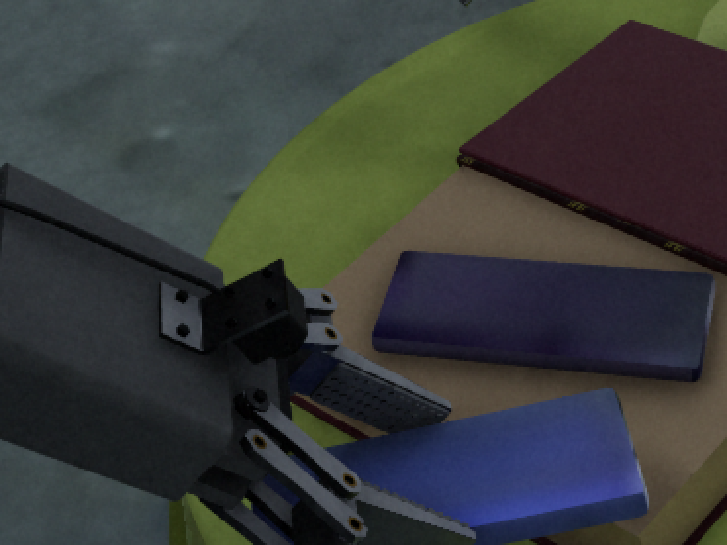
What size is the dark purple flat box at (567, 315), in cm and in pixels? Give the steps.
True size ≈ 15.0 cm
Edges: (384, 298), (709, 329)
Apparent size = √((709 − 384)² + (329 − 298)²) = 326 px
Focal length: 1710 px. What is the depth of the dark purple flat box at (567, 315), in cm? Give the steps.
Distance from the camera = focal length × true size / apparent size = 1710 × 15.0 / 326 = 78.7 cm
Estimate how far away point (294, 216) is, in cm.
96.0
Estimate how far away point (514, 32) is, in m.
1.050
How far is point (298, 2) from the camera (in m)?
2.420
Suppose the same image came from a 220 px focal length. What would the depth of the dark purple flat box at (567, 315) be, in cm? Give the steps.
Distance from the camera = focal length × true size / apparent size = 220 × 15.0 / 326 = 10.1 cm
